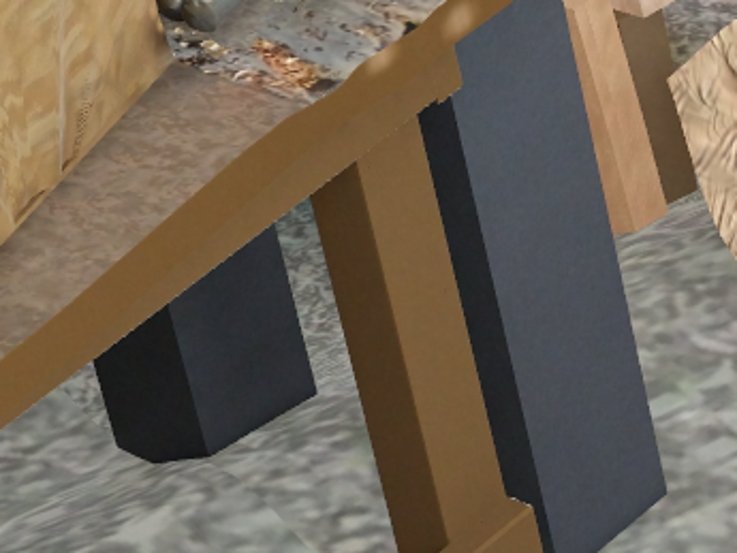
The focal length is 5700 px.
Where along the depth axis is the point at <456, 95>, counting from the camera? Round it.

4.6 m.

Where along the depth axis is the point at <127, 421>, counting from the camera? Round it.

5.3 m.

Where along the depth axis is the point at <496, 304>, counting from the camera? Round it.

4.8 m.

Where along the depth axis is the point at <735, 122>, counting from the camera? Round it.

5.2 m.

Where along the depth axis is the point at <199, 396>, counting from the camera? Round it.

5.2 m.

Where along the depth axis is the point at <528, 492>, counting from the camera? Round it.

4.9 m.

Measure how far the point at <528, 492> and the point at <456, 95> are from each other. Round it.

0.4 m.

